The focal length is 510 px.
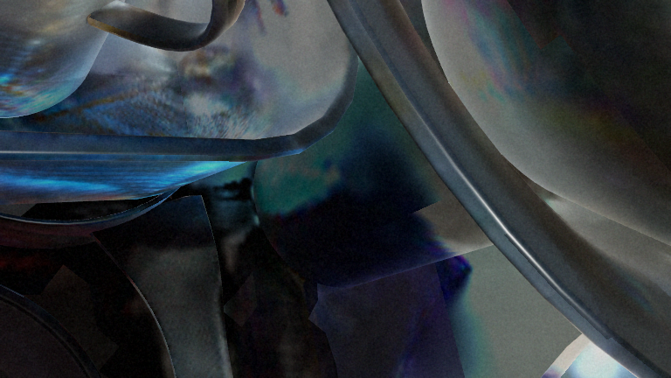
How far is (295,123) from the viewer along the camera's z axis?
0.134m

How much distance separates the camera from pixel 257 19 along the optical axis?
164mm

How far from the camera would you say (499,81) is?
3.71 inches

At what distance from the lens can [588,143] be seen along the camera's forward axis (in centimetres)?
8.1

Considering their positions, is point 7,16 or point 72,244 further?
point 72,244

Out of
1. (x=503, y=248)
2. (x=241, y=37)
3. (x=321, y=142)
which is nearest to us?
(x=503, y=248)

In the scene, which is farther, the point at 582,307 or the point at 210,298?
the point at 210,298

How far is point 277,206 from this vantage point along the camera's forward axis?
0.222 m

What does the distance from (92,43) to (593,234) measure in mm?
142

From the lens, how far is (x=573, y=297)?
70 millimetres

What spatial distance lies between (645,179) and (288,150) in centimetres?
6.8

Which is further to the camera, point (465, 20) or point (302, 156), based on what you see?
point (302, 156)

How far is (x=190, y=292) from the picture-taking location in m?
0.184

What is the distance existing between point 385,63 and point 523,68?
29 mm

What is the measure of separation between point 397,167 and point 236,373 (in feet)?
0.361

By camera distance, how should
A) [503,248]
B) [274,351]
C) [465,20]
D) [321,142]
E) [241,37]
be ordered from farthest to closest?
[274,351] → [321,142] → [241,37] → [465,20] → [503,248]

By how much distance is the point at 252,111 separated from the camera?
0.163m

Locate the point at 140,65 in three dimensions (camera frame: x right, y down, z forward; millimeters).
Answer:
(-71, -45, 187)

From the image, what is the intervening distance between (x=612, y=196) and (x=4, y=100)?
5.86 inches

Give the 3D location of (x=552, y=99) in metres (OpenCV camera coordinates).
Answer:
(0.034, -0.014, 0.080)

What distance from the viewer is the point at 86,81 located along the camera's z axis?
173 mm

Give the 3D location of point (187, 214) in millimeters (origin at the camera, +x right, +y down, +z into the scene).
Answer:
(-56, 10, 194)

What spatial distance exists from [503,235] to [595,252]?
1.41 inches
